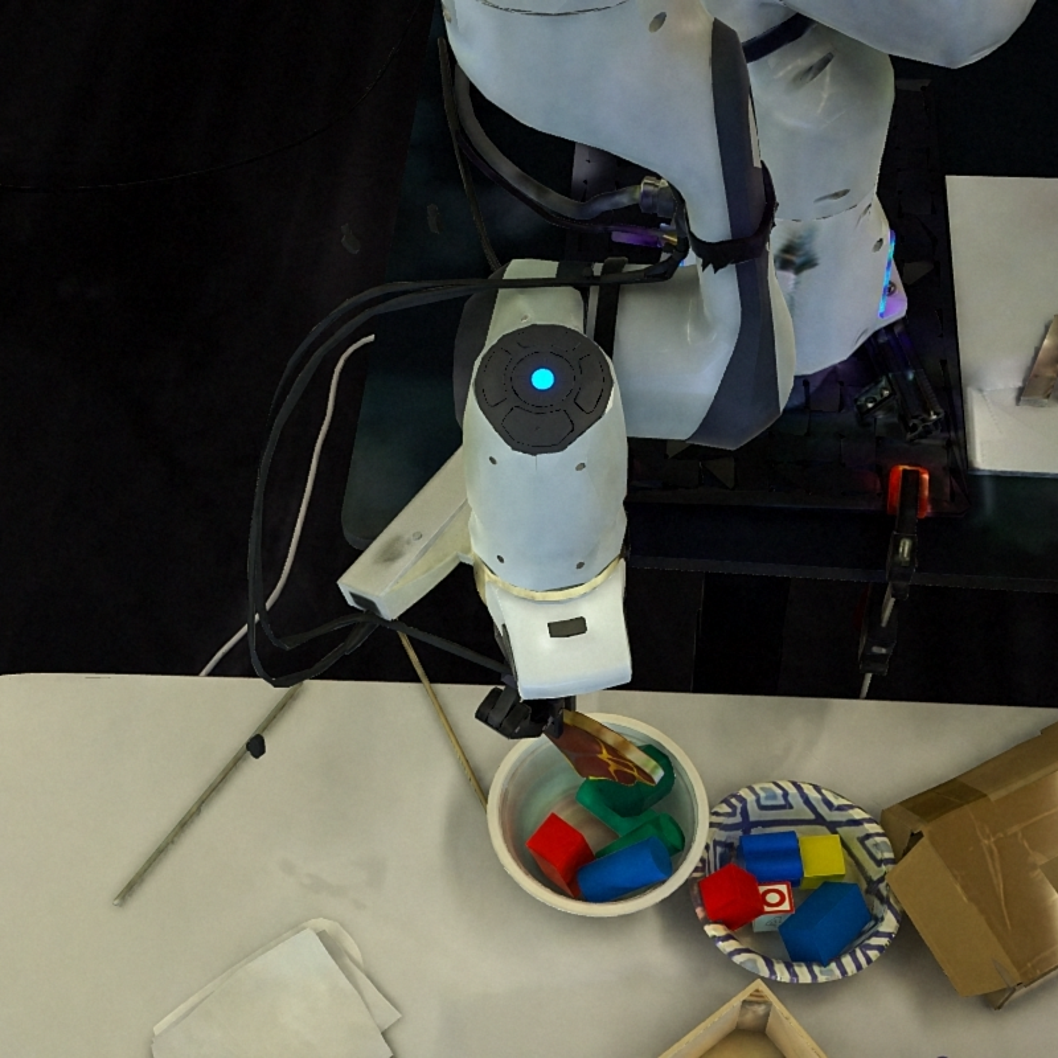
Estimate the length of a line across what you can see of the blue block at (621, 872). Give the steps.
Physical size ~ 6.6 cm
Opposite edges: (580, 889), (668, 853)
Apparent size = sqrt((668 - 580)**2 + (889 - 853)**2) = 95 px
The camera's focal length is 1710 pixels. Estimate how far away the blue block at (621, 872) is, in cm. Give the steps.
Depth = focal length * physical size / apparent size = 1710 * 6.6 / 95 = 118.8 cm
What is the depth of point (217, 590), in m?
2.294
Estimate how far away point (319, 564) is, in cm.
230.9
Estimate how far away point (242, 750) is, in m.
1.306
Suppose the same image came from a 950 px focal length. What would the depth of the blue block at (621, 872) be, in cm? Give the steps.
Depth = focal length * physical size / apparent size = 950 * 6.6 / 95 = 66.0 cm
